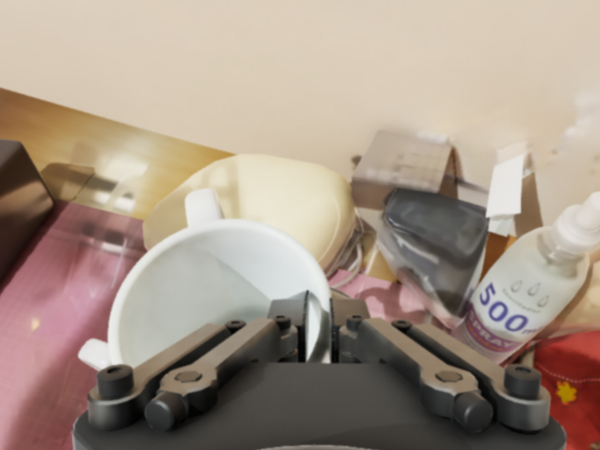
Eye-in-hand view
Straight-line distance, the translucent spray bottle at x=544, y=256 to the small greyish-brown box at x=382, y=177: 20.3cm.
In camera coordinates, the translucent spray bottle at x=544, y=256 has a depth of 30.5cm.
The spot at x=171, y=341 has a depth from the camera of 22.2cm.
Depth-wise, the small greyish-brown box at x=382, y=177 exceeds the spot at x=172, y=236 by 29.1cm.
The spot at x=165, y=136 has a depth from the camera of 64.7cm.
